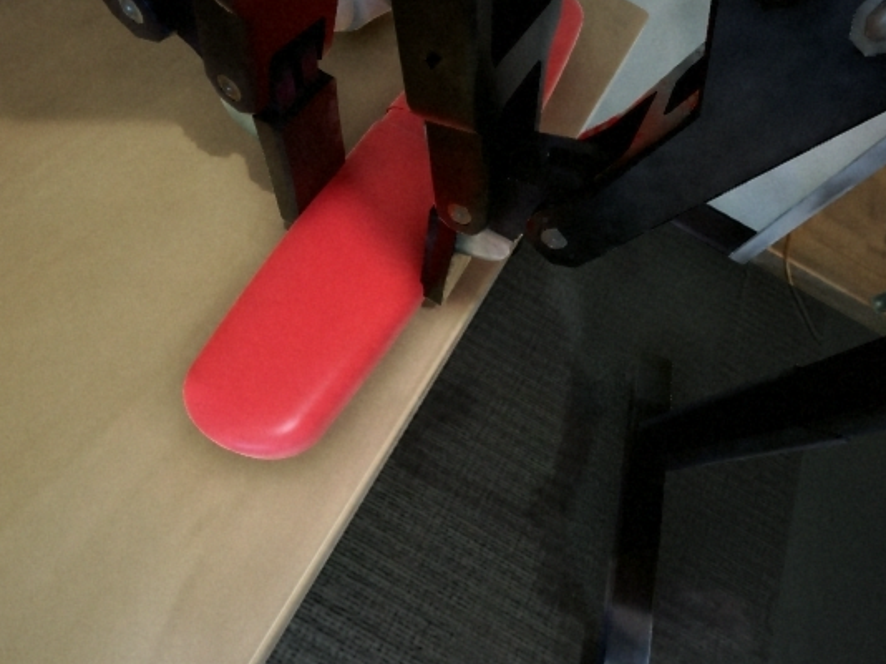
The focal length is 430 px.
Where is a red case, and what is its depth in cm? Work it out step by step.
Location: (304, 317)
Endpoints: (275, 248), (396, 338)
Size in pixels = √((396 − 275)² + (338 − 248)²) = 151 px
Physical size ≈ 3.9 cm
Depth = focal length × physical size / size in pixels = 430 × 3.9 / 151 = 11.1 cm
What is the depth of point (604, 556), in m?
0.859
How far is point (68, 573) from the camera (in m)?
0.096
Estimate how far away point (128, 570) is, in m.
0.098
